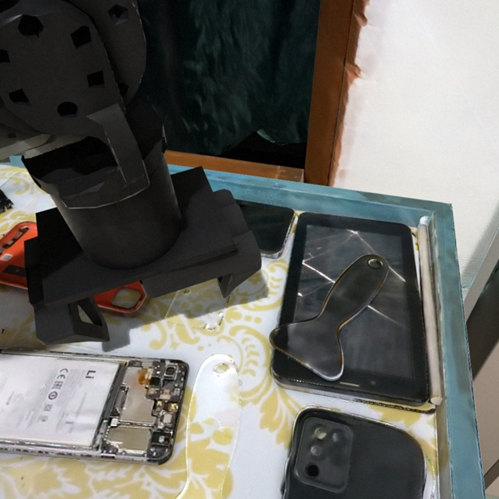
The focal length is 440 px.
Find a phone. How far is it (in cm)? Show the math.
Pixel: (55, 407)
Edge pixels: (87, 459), (94, 353)
Span in the image = sqrt((94 - 87)^2 + (459 - 353)^2) = 106 px
Actual span ≈ 7.7 cm
Distance = focal length * actual span / span in the image = 440 * 7.7 / 106 = 32.0 cm
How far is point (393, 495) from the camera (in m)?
0.26
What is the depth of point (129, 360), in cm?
33.1
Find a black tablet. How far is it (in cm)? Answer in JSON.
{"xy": [389, 335], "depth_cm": 34.1}
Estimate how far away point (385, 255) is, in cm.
40.8
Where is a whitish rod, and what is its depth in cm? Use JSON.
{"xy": [429, 290], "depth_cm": 37.5}
